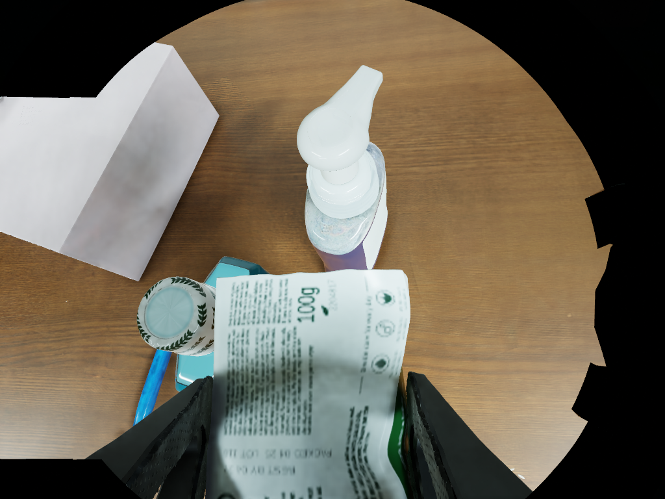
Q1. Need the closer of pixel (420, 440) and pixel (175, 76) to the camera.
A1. pixel (420, 440)

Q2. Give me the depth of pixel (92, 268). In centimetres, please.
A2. 36.9

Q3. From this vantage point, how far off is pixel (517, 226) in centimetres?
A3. 32.3

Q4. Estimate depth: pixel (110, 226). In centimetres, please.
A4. 30.6

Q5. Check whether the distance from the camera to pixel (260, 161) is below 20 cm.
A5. no

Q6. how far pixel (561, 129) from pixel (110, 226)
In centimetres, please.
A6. 39.8

